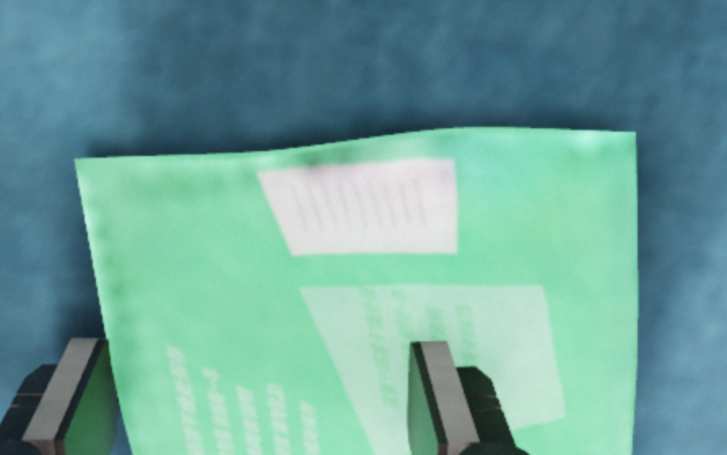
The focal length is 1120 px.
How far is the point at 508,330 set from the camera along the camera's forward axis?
0.210m

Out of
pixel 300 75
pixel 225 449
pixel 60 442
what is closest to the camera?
pixel 60 442

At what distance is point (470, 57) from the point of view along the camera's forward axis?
0.196 meters

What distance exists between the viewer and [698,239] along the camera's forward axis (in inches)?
8.26

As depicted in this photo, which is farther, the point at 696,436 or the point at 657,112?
the point at 696,436

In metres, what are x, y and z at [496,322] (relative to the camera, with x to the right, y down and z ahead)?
(0.025, 0.018, 0.209)

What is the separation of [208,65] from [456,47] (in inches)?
1.69

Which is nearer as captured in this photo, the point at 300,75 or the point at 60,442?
the point at 60,442

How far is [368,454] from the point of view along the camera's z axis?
220 millimetres

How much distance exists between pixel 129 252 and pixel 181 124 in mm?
25

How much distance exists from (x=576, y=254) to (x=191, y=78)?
0.247ft

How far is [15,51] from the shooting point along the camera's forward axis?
0.194m

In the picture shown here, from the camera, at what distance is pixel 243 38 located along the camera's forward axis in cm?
19.4

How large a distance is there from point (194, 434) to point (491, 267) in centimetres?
6.6

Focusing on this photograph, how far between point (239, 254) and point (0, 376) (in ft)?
0.187

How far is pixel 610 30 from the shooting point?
194 millimetres

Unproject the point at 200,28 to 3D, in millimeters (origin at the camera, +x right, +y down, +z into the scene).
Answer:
(-28, -34, 193)

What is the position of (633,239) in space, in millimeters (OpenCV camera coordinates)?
(49, 2, 204)

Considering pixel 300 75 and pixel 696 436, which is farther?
pixel 696 436

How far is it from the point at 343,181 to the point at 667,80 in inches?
2.33

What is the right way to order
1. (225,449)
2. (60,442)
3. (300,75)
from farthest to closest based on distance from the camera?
(225,449) → (300,75) → (60,442)

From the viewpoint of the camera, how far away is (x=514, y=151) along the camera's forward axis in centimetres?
19.6

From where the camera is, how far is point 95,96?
0.647 ft
